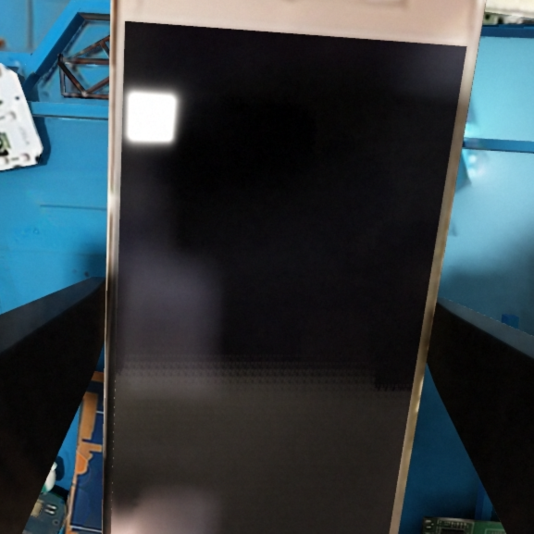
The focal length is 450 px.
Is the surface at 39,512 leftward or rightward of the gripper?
left
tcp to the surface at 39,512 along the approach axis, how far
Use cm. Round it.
5
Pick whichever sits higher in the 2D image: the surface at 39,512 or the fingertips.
the fingertips
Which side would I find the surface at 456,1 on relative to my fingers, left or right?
right
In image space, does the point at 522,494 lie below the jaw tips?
yes
